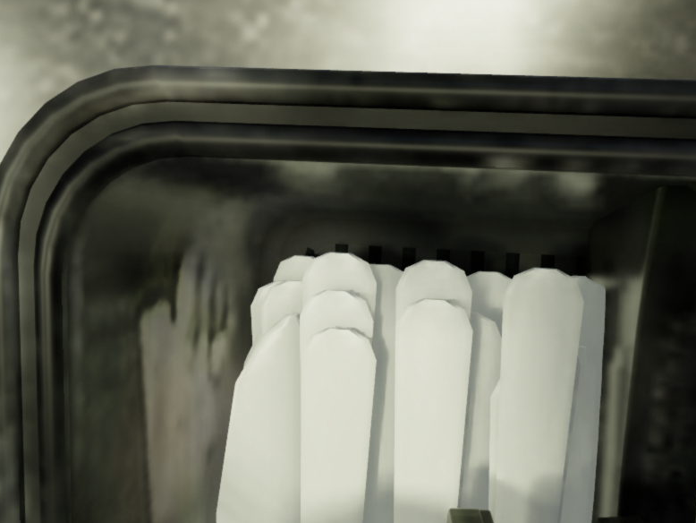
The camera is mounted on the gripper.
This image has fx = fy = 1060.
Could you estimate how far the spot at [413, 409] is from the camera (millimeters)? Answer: 178 millimetres
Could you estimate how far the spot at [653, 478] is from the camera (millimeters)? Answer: 172 millimetres
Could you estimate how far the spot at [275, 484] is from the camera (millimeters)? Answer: 195 millimetres
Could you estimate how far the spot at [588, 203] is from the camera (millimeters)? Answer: 173 millimetres
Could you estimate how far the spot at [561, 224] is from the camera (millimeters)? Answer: 205 millimetres
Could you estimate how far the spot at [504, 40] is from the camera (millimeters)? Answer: 211 millimetres
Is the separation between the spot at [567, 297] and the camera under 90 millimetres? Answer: No
